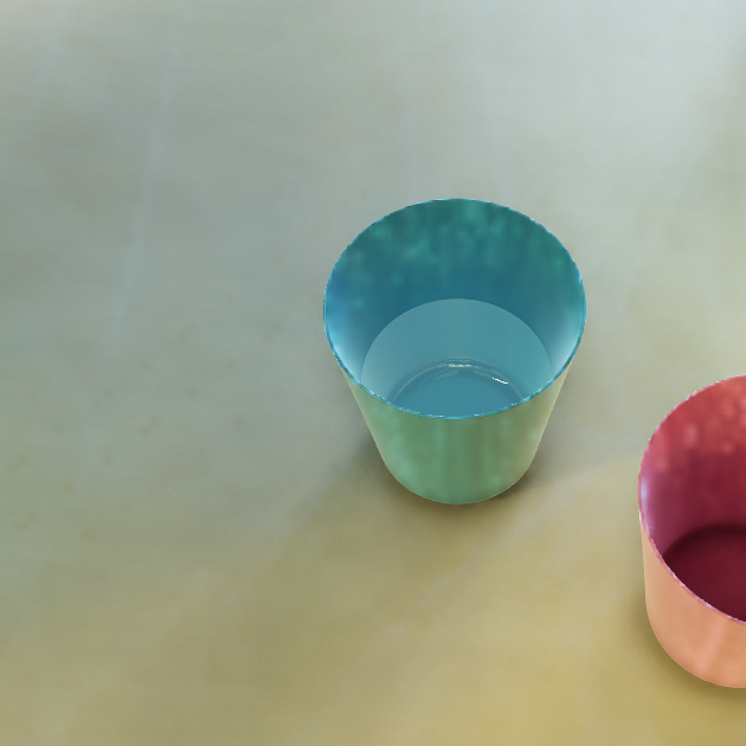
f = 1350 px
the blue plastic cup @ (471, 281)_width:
7cm.
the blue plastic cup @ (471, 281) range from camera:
43cm.
